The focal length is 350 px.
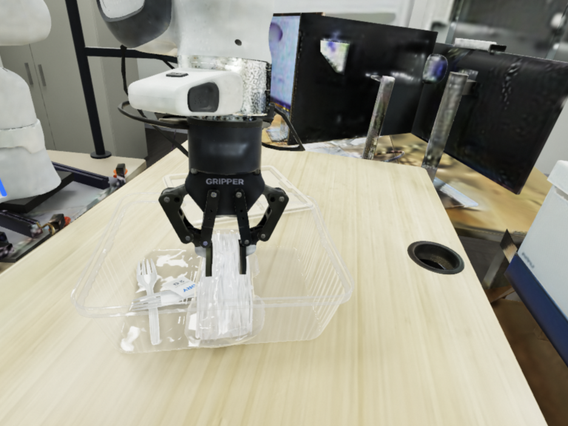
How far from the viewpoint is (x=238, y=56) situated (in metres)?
0.29

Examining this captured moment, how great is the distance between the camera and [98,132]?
1.05 meters

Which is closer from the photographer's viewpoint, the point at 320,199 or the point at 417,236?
the point at 417,236

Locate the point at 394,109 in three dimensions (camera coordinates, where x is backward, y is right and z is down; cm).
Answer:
(-115.6, 36.5, -34.2)

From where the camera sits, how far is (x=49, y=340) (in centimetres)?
39.1

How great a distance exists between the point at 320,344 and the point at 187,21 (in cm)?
36.3

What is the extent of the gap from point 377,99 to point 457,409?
86.3 centimetres

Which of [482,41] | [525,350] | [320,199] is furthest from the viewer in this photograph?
[482,41]

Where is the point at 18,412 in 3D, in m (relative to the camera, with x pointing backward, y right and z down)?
(-0.321, -0.245, 0.184)

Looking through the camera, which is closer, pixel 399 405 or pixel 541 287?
pixel 399 405

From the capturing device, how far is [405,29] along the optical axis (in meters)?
1.06

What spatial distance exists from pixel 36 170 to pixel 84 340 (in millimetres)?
507

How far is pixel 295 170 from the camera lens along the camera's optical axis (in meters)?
0.88

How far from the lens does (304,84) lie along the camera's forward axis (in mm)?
962

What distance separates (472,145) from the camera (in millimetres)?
1121

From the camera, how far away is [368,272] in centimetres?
54.6

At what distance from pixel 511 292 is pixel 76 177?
126.0 centimetres
